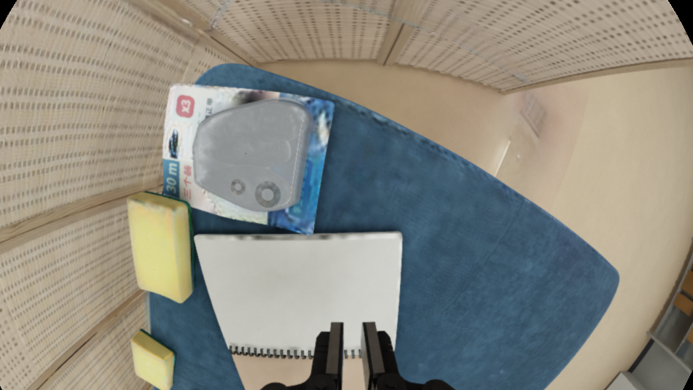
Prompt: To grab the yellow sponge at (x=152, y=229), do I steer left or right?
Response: left

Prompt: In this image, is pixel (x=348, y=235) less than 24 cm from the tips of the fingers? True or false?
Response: true

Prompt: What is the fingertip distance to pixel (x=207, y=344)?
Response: 27.9 cm

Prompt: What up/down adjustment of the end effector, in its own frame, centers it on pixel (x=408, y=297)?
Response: down by 6.5 cm

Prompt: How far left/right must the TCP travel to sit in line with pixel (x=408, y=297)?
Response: right by 6.5 cm

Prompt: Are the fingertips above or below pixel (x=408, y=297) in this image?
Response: below

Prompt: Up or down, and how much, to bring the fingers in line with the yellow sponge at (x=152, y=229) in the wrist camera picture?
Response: up by 2.0 cm

